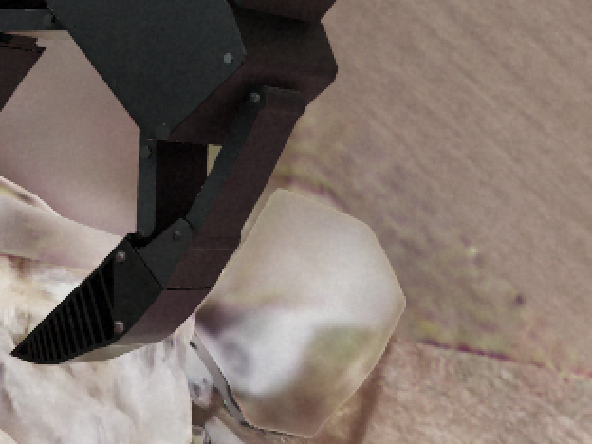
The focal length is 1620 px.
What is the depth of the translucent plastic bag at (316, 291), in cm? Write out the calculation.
Real size: about 15.8 cm
Edges: (239, 407), (362, 222)
Apparent size = sqrt((362 - 239)^2 + (407 - 222)^2) = 222 px
Depth = focal length * real size / apparent size = 1620 * 15.8 / 222 = 115.3 cm
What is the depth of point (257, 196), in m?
0.497
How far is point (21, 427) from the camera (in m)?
0.892
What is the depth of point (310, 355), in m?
1.097
